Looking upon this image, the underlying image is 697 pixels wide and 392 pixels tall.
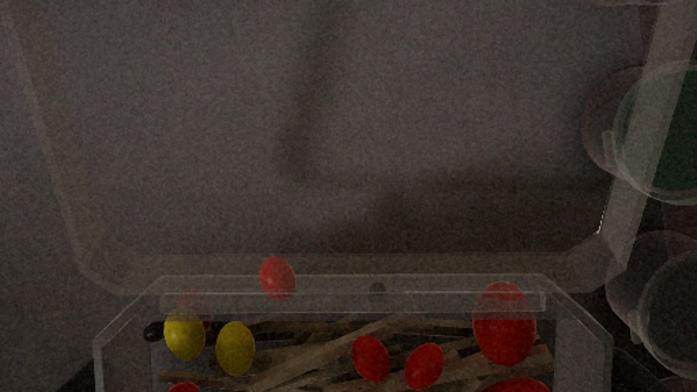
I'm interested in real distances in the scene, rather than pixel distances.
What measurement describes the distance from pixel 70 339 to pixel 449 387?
0.076 m

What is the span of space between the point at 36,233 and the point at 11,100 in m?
0.025

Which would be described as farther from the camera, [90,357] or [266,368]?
[90,357]

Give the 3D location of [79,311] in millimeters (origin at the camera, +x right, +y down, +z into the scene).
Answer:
(-53, 23, 119)

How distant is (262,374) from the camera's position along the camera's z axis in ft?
0.310

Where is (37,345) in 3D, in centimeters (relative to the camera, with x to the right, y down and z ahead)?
(-6.2, 3.0, 12.0)

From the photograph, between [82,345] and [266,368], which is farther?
[82,345]

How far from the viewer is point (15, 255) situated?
0.382 feet

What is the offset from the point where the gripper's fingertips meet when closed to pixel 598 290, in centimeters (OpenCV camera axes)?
(4.9, -1.1, 2.1)

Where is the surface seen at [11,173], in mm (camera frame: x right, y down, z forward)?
(-63, -4, 113)

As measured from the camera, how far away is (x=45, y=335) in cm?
12.0

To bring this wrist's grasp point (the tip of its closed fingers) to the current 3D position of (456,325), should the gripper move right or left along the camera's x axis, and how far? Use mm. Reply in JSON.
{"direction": "right", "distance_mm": 18}

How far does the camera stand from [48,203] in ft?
0.376

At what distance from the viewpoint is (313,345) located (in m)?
0.101

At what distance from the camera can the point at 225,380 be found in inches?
3.86

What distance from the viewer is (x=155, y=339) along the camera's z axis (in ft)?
0.306

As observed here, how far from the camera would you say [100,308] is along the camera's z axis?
119mm

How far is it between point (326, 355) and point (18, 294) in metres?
0.066

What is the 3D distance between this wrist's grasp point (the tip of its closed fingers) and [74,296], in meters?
0.059

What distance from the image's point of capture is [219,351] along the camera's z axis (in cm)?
8.9

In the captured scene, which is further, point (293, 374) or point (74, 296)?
point (74, 296)

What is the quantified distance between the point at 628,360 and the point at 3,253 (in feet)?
0.369

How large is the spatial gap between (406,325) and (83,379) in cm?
4.9
